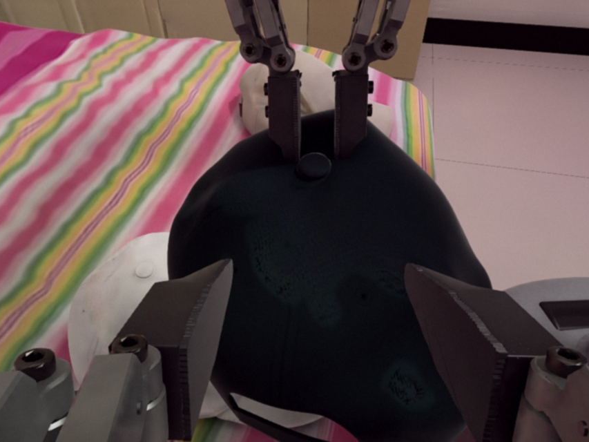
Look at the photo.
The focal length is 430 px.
nearest pick (pixel [583, 255], pixel [563, 432]) = Pixel [563, 432].
camera-to-pixel [544, 140] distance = 156.8 cm.
distance camera to pixel [257, 101] = 66.4 cm.
